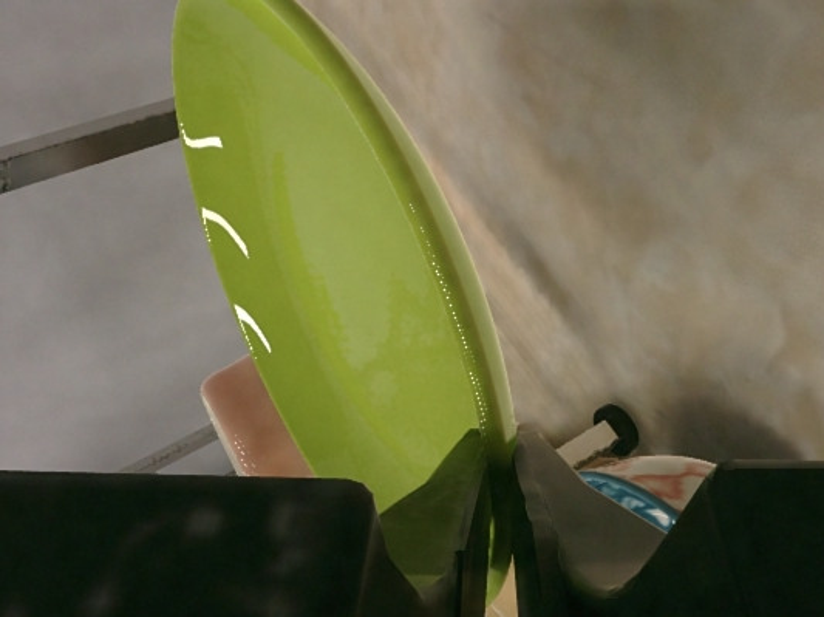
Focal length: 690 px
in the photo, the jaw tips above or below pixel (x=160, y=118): Below.
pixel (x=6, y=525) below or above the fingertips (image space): Below.
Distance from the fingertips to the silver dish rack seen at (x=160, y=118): 30.6cm.
